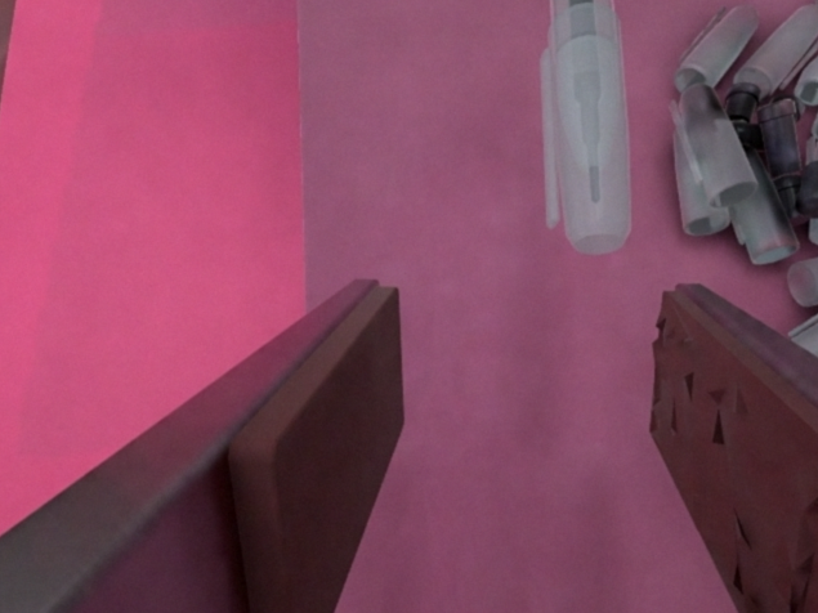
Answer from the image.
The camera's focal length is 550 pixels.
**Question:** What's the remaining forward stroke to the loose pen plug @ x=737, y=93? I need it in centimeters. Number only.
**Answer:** 8.5

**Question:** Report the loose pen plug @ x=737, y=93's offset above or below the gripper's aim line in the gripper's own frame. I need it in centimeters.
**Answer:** up 4.2

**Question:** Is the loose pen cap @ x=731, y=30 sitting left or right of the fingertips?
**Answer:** right

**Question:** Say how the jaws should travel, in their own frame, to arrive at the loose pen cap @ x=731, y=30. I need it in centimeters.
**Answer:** right 5.7, up 5.8 and forward 9.3

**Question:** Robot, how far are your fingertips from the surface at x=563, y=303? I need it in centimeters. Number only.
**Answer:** 6.1

